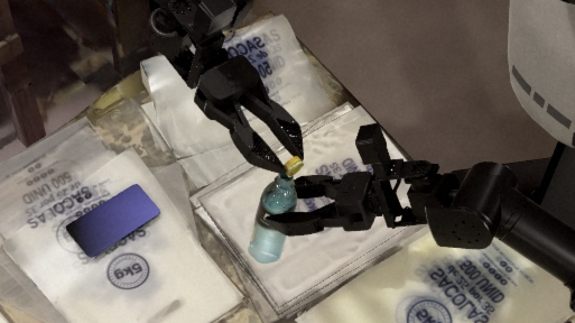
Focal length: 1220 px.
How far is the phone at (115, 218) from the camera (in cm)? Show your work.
Actual span ≈ 15.0 cm
Edges: (77, 244), (149, 196)
Span in the image = √((149 − 77)² + (244 − 196)²) = 87 px
Distance from the camera = focal length × actual span / span in the image = 1220 × 15.0 / 87 = 210.3 cm
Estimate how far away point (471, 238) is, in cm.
175.4
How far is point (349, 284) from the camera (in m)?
1.955
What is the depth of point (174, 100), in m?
2.191
